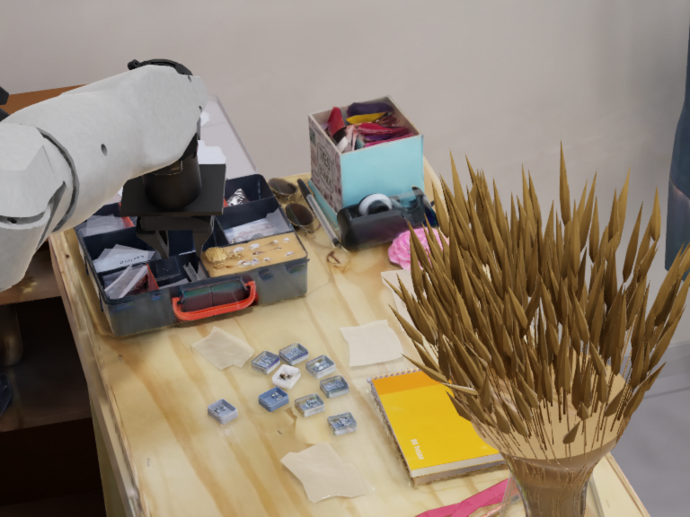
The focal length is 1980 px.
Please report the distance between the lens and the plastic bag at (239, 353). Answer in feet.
6.6 feet
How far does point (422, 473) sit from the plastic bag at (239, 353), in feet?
0.9 feet
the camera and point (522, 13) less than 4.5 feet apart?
No
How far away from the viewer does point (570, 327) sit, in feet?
5.0 feet
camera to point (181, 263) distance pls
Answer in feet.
6.8 feet
